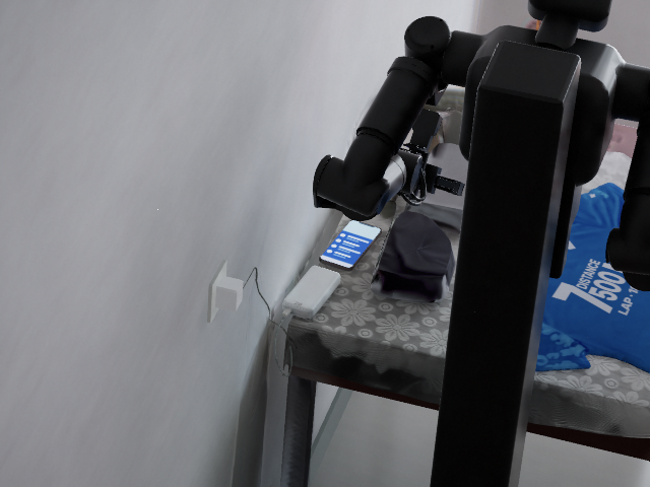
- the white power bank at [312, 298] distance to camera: 4.68 m
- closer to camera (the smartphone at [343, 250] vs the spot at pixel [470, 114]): the spot at pixel [470, 114]
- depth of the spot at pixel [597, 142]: 4.13 m
